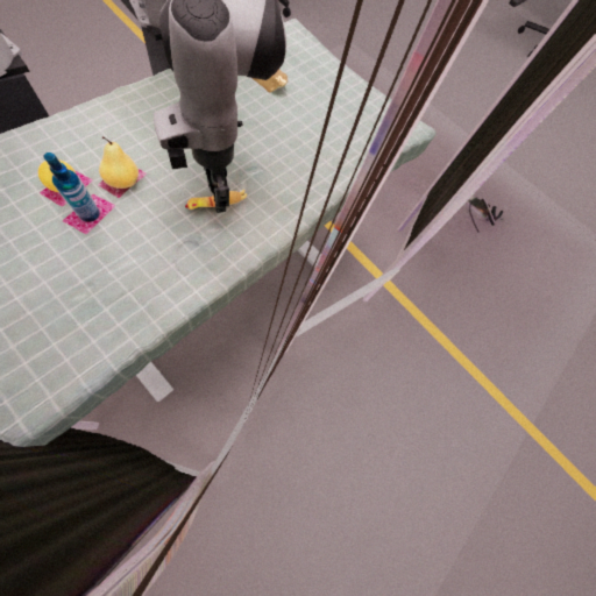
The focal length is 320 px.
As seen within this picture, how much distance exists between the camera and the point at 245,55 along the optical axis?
47.7 centimetres

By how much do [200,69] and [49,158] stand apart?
302 millimetres

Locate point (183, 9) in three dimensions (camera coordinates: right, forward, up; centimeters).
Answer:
(-13.6, 37.7, 34.2)

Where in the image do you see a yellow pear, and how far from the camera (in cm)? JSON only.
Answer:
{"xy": [114, 169], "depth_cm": 64.2}

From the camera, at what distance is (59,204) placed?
64.8cm

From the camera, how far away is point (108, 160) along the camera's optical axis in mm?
634

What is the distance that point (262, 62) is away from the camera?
48.8 centimetres

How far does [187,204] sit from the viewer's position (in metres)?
0.680

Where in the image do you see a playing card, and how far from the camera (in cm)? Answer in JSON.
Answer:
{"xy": [79, 224], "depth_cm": 63.8}

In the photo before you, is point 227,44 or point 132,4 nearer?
point 227,44

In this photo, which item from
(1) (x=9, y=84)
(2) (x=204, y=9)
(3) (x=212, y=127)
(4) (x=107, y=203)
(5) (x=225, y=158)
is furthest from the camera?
(1) (x=9, y=84)

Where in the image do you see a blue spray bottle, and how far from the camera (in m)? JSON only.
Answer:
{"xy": [64, 186], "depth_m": 0.551}

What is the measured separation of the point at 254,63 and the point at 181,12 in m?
0.135

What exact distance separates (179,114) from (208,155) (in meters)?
0.070

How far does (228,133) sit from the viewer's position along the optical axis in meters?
0.509

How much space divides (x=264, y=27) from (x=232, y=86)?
0.105 meters

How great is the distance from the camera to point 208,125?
480 millimetres

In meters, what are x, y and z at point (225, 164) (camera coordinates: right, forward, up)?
(-0.131, 0.571, 0.240)

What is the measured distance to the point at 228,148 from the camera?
21.51 inches

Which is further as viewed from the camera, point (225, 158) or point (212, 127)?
point (225, 158)
